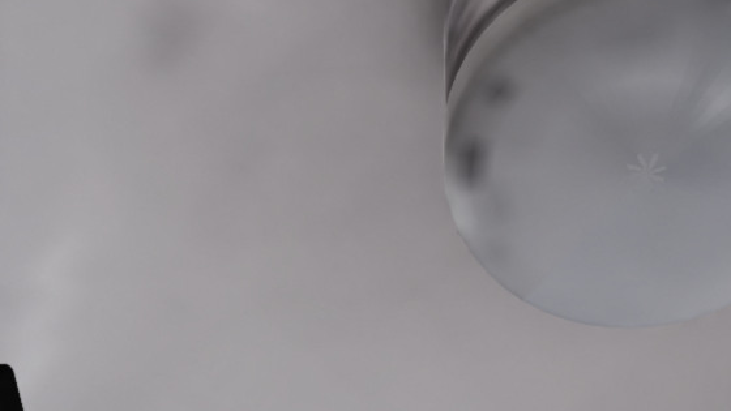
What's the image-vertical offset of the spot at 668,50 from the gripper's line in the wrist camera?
Shift 7 mm up to line up.
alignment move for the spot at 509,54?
Move 9 mm to the right and 7 mm up.
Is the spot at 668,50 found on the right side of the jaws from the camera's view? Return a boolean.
True
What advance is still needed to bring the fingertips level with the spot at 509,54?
Roughly 62 mm.
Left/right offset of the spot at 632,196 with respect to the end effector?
Maybe 28 mm to the right.
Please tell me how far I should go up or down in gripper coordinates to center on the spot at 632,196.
The TCP, moving up or down in the gripper's own frame to center on the spot at 632,196, needs to go 18 mm down.
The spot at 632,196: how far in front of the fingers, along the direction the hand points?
That'd be 61 mm.
